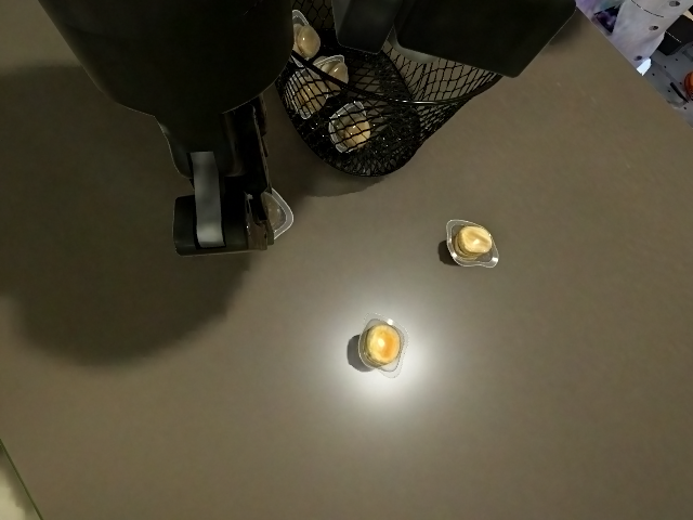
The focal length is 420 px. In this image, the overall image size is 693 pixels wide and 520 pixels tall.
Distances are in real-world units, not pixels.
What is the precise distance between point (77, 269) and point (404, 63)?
32.2cm

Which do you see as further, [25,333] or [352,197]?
[352,197]

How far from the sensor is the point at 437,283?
32.5 centimetres

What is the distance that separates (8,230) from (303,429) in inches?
9.13

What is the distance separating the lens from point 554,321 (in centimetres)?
33.6

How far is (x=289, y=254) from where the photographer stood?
30.8 cm

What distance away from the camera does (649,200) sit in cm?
40.1

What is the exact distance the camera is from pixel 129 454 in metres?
0.247

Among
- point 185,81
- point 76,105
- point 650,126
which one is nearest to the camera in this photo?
point 185,81

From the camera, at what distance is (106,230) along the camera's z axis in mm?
286

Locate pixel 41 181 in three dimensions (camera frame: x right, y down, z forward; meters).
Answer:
(-0.209, -0.054, 0.288)

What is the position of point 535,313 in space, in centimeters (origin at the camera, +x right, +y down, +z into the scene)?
(15.1, 4.3, 33.5)

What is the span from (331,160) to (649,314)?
29.8 centimetres

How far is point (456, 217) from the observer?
349 millimetres

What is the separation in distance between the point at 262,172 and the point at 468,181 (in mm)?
227

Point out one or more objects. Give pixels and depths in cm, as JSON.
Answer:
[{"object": "black wire mesh basket", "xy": [414, 104], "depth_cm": 23.6}]

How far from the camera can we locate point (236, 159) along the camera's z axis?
160 millimetres

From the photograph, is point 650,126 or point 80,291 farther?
point 650,126
